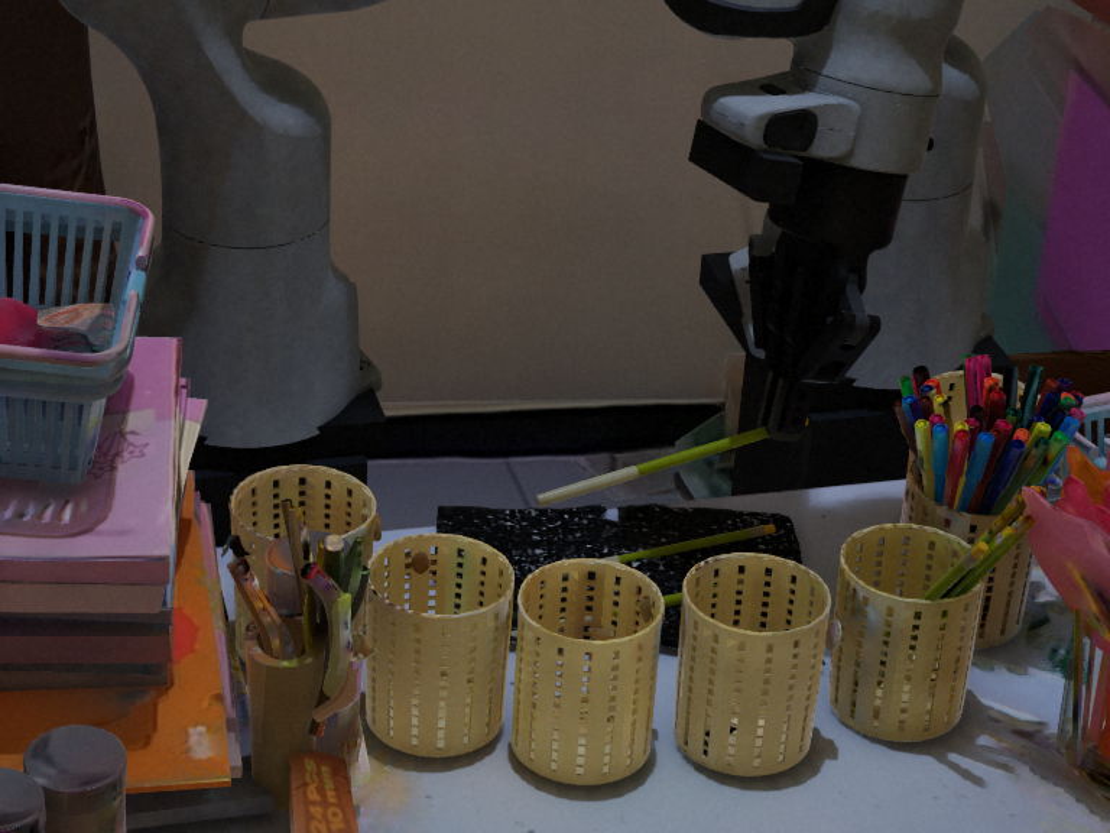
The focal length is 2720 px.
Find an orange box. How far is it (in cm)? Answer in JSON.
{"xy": [323, 812], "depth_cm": 145.5}
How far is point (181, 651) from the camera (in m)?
1.521
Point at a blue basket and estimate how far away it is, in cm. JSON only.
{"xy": [135, 258], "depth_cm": 145.7}
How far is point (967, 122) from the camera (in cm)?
185.0
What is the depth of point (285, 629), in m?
1.460
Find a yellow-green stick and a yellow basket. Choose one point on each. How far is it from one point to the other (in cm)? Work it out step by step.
Yellow-green stick: at (555, 493), depth ≈ 158.7 cm
Yellow basket: at (441, 657), depth ≈ 151.6 cm
Difference in the image plane ≈ 10.9 cm
Depth difference = 158.7 - 151.6 = 7.1 cm
Straight-line distance = sqrt(difference in the image plane^2 + depth difference^2) = sqrt(10.9^2 + 7.1^2) = 13.0 cm
